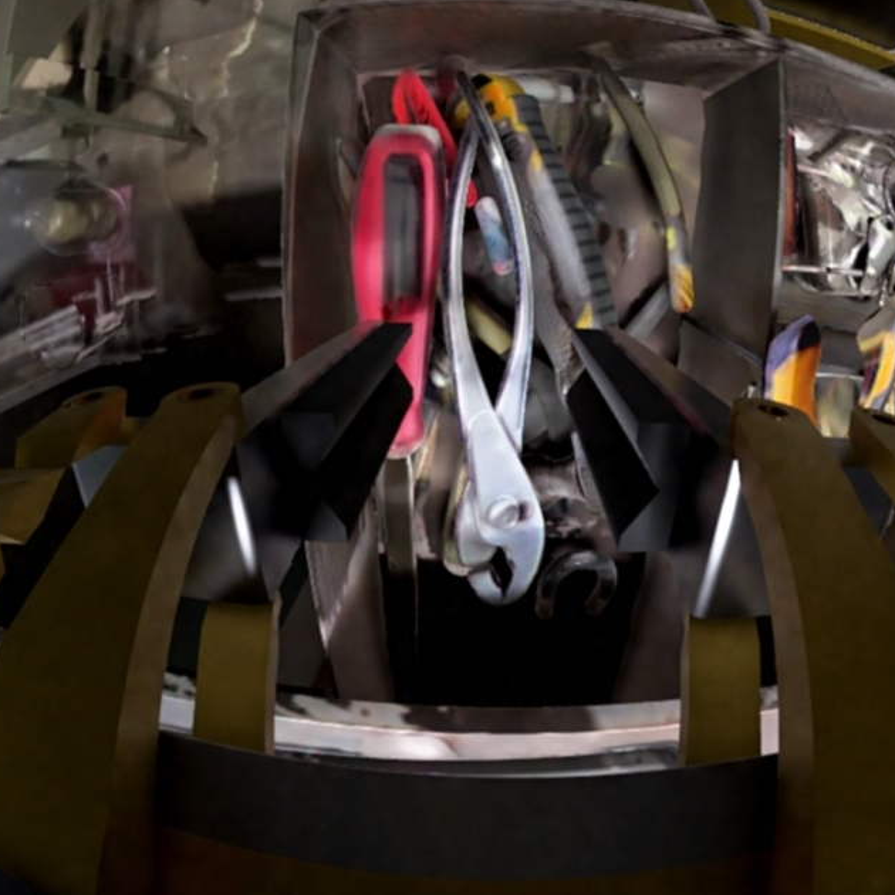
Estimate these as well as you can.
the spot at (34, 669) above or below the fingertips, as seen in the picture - below
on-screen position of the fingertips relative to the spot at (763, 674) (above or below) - above
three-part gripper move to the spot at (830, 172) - 144 millimeters right, then 73 millimeters up, then 76 millimeters forward
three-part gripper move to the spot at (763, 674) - 168 millimeters right, then 209 millimeters down, then 70 millimeters forward
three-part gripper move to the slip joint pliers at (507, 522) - 5 millimeters right, then 75 millimeters down, then 45 millimeters forward
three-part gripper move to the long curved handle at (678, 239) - 69 millimeters right, then 33 millimeters up, then 65 millimeters forward
